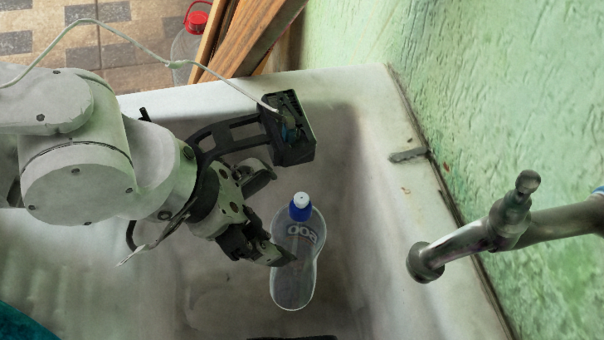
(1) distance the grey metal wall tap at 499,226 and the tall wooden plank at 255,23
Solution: About 35.6 cm
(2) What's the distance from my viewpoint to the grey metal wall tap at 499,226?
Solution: About 29.8 cm
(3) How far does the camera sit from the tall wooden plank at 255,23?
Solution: About 57.6 cm
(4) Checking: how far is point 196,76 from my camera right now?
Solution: About 120.7 cm
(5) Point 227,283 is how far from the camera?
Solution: About 79.2 cm
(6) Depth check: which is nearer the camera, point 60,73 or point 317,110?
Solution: Point 60,73
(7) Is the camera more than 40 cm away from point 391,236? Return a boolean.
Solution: True
